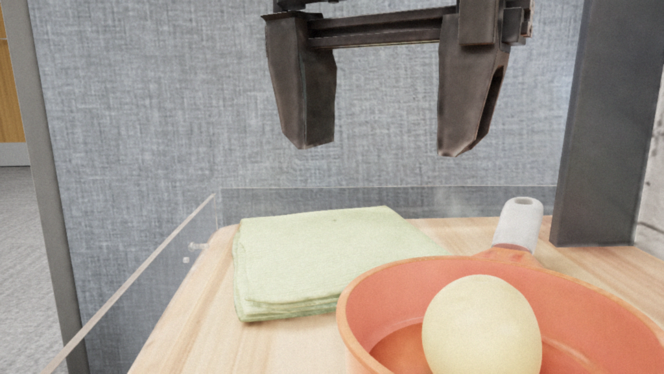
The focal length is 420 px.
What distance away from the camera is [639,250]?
23.4 centimetres

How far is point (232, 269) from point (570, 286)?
0.15 metres

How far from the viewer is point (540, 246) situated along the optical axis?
0.24 m

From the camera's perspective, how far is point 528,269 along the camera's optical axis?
0.15 meters

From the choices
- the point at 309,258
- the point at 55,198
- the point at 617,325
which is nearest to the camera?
the point at 617,325

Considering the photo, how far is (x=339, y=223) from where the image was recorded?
0.24 meters

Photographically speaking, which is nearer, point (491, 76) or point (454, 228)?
point (491, 76)

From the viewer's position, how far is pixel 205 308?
0.586 ft

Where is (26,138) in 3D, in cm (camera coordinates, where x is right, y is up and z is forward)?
(-21.9, 3.5, 30.3)

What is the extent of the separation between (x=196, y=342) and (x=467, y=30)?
13.9 cm

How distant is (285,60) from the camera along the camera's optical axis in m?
0.16

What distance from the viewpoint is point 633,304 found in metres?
0.18

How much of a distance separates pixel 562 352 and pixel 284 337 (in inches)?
3.79

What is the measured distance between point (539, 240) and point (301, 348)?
169 millimetres

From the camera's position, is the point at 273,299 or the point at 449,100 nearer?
the point at 449,100

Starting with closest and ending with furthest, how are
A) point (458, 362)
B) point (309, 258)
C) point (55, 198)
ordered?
point (458, 362) → point (309, 258) → point (55, 198)

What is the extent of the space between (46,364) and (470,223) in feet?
4.03

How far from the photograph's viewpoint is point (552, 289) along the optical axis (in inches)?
5.82

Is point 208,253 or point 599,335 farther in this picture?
point 208,253

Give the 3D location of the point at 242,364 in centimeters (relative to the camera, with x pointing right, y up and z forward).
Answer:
(-3.0, -6.0, 14.3)

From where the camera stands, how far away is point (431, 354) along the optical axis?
0.373 ft

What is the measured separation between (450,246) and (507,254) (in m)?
0.08

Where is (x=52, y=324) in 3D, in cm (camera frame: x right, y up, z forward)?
(-83.7, -41.1, 126.8)
